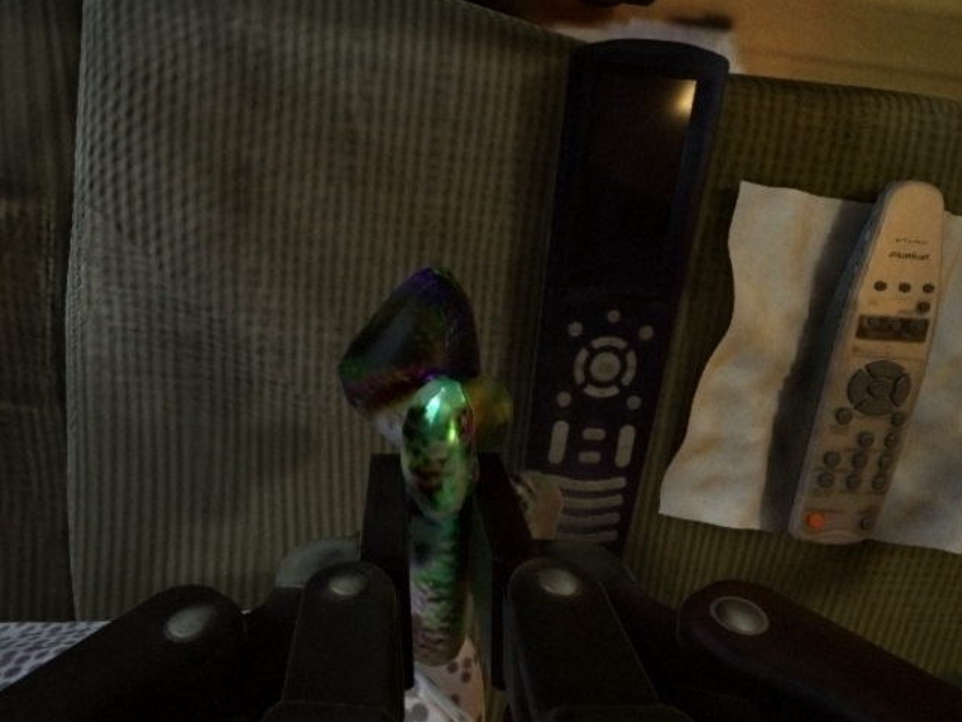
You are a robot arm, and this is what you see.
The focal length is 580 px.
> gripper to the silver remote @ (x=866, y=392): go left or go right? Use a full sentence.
With the gripper as reference, the silver remote @ (x=866, y=392) sits to the right.
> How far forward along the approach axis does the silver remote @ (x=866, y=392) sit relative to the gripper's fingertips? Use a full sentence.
Along where the gripper points, the separation between its tips and the silver remote @ (x=866, y=392) is 0.142 metres.
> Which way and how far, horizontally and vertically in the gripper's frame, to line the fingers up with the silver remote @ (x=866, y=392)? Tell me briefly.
Shift 0.202 metres to the right and 0.030 metres down.
